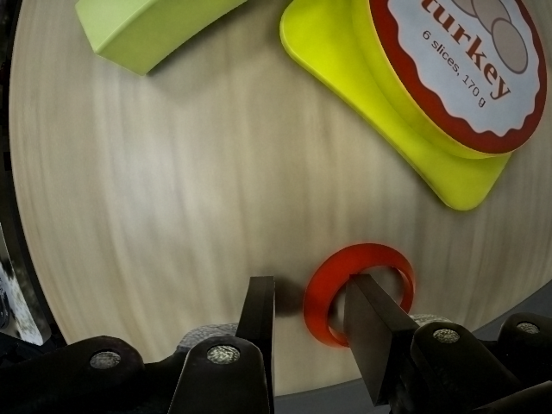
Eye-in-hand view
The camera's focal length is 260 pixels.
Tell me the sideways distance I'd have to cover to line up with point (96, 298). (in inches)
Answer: 3.4in to the left
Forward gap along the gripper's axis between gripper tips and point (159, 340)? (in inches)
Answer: 0.3in
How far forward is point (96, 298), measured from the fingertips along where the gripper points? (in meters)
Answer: 0.006m
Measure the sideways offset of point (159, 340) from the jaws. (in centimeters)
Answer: 5.8cm to the left
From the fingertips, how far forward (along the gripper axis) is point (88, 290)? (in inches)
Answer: 0.2in
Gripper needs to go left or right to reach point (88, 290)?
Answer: left
